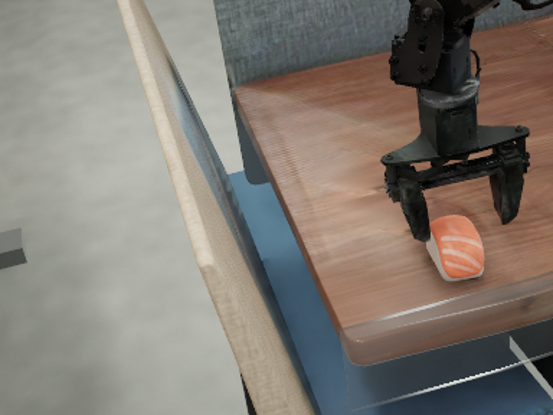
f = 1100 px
### How far off is pixel (424, 248) from whoever took this picture?
A. 84 centimeters
B. 382 centimeters
C. 818 centimeters
D. 179 centimeters
A.

### What's the camera's distance to pixel (101, 219)?
A. 840 centimeters
B. 219 centimeters
C. 429 centimeters
B.

### Next, the distance between pixel (205, 307) and pixel (242, 139).
A. 149 centimeters
B. 83 centimeters
B.

### How far is pixel (101, 219) away from pixel (228, 68)?
A. 23 centimeters
B. 40 centimeters
C. 68 centimeters
D. 116 centimeters
D.

### Estimate the real-world distance between pixel (330, 381) and pixel (424, 248).
A. 77 centimeters
B. 42 centimeters
C. 13 centimeters
D. 23 centimeters
D.

### Determine whether pixel (330, 381) is positioned at a distance of less than 50 centimeters from the camera.
A. No
B. Yes
A.

### Give me the range from the camera to pixel (267, 35).
A. 107 centimeters
B. 323 centimeters
C. 186 centimeters
A.

### Pixel (228, 68) and pixel (205, 307): which one is nearer to the camera?
A. pixel (228, 68)
B. pixel (205, 307)
A.

